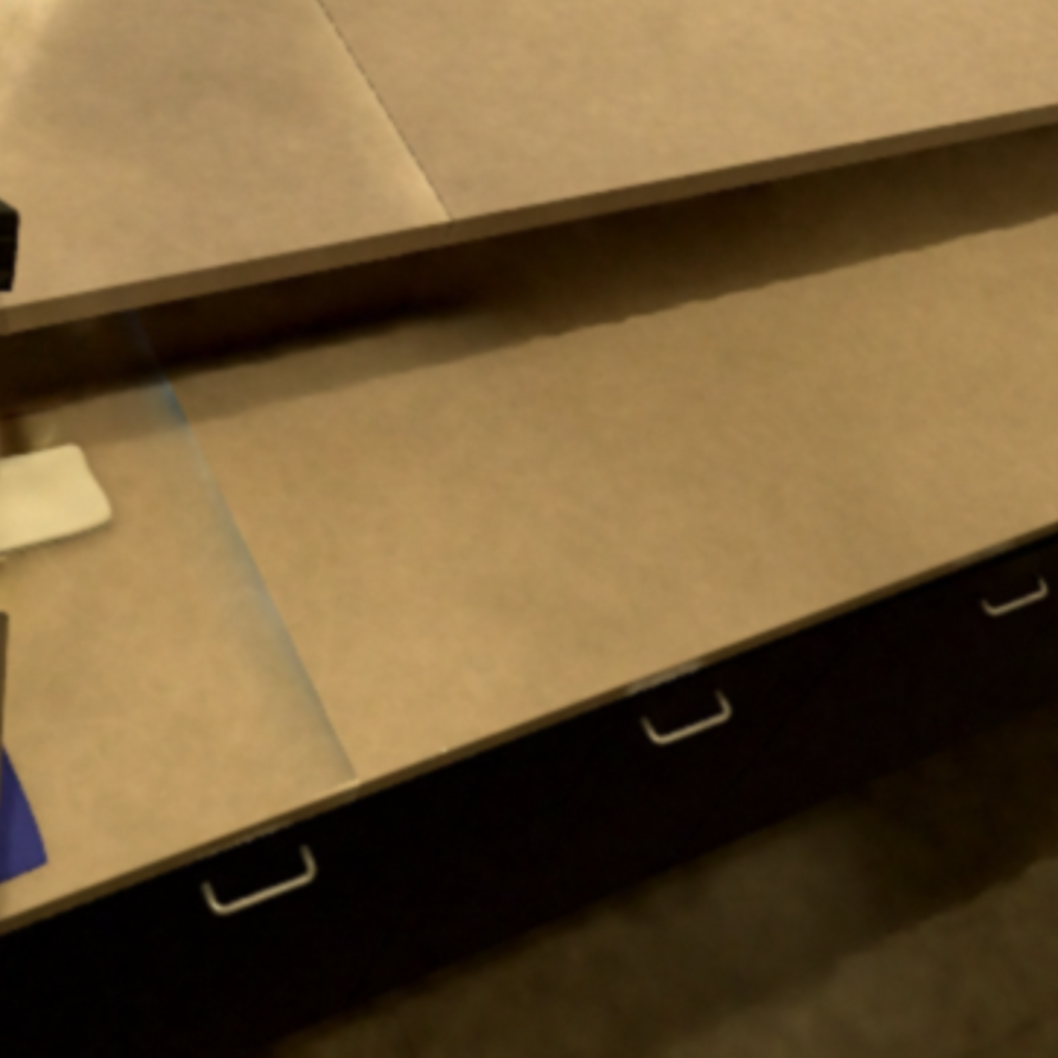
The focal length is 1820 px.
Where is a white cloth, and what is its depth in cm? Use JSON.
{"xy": [7, 517], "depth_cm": 166.7}
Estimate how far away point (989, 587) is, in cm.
216.2
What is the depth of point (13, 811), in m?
1.507
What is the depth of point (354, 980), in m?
2.155
